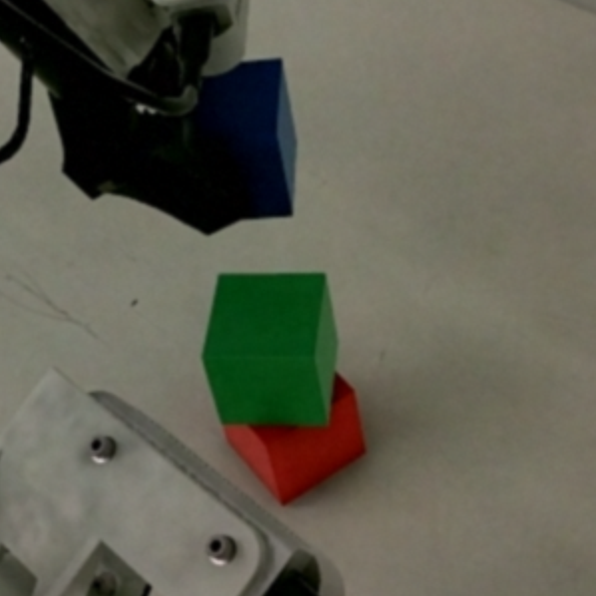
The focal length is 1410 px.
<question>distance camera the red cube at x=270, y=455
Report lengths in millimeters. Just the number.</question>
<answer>642</answer>
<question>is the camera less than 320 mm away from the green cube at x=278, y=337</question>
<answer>No</answer>
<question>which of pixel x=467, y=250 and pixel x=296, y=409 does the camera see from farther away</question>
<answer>pixel x=467, y=250</answer>
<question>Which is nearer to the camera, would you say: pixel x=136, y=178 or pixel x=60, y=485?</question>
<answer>pixel x=60, y=485</answer>
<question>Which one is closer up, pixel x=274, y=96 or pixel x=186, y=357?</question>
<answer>pixel x=274, y=96</answer>
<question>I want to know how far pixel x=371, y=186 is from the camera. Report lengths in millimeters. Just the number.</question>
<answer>813</answer>
